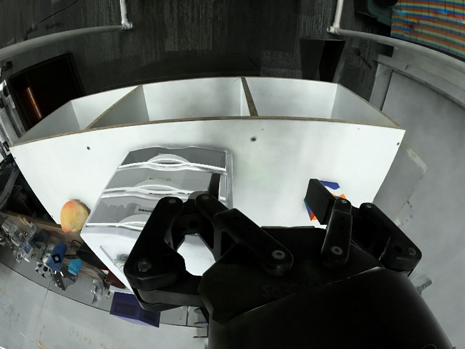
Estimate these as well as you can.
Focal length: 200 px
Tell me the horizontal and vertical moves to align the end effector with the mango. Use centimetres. left 38.9 cm; down 14.7 cm
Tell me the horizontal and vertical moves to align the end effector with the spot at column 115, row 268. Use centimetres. left 19.2 cm; down 14.0 cm
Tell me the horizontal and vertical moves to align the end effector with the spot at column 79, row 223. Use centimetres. left 38.1 cm; down 17.8 cm
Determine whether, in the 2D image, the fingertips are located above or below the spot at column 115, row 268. above
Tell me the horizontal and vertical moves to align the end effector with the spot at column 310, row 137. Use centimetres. right 10.2 cm; up 0.7 cm
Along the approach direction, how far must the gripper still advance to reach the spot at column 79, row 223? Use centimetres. 14.8 cm
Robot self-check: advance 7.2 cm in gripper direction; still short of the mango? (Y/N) Y
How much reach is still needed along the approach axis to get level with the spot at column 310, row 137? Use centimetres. 14.9 cm
